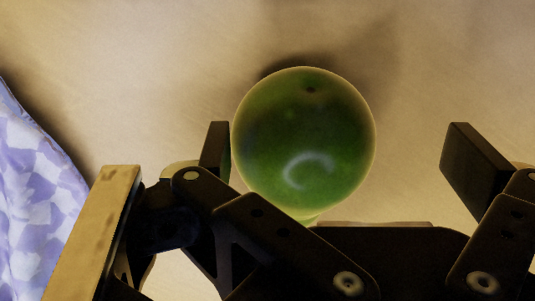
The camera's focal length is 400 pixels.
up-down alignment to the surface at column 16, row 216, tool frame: Down by 54 mm
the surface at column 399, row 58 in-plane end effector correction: Right by 39 mm, then up by 18 mm
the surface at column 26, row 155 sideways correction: Left by 152 mm
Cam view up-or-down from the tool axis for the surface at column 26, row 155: Down
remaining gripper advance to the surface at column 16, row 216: 7 mm
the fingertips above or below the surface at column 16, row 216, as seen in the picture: Above
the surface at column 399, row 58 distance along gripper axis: 45 mm
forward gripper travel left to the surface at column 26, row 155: 23 mm
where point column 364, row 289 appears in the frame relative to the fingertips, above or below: Below
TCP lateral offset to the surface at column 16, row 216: Left by 157 mm
